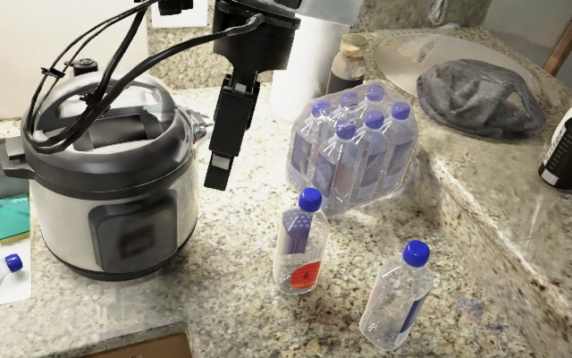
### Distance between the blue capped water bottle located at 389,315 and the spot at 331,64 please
558 mm.

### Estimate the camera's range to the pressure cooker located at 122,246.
658 mm.

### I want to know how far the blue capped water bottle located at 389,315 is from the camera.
661 mm.

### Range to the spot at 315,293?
770 mm.

